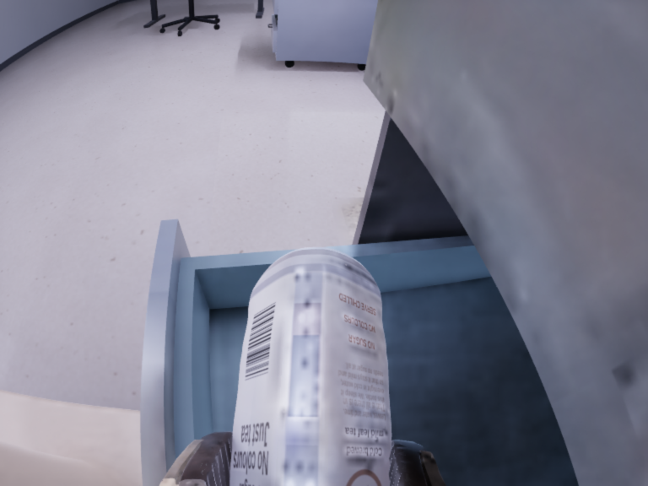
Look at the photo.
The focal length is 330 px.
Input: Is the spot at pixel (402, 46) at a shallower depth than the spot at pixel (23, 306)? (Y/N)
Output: Y
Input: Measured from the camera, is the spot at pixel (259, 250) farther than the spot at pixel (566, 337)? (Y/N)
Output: Y
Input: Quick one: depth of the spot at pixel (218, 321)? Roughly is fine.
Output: 14 inches
